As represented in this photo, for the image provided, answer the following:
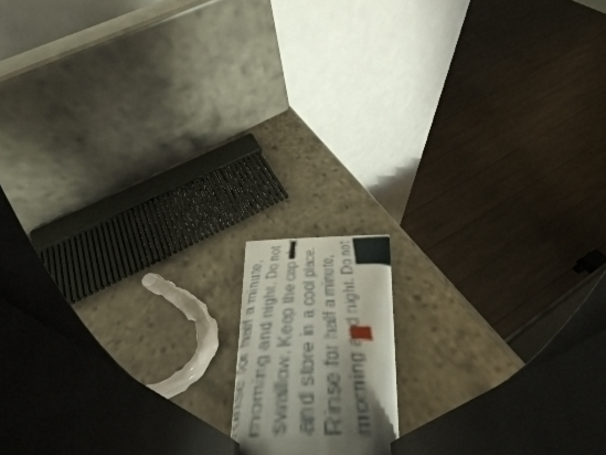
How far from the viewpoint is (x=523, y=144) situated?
125.2 centimetres

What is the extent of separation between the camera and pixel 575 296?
246mm

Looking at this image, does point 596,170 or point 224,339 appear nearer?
point 224,339

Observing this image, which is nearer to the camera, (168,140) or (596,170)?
(168,140)

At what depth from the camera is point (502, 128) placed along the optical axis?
4.289 feet

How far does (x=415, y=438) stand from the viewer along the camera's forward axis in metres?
0.058

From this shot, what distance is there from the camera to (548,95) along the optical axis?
1377mm

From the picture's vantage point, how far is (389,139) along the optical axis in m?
0.349

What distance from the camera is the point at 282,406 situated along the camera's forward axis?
0.259ft

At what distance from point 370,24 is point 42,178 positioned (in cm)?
23.5

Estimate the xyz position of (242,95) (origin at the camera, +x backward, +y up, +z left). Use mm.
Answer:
(-195, 83, 38)

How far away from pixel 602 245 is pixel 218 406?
1.349 m

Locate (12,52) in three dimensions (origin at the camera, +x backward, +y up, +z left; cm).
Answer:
(-14.4, 8.0, 13.3)

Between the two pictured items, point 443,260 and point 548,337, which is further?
point 443,260

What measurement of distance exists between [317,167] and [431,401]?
137 millimetres

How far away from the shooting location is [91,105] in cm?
15.7

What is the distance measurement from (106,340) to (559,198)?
4.654ft
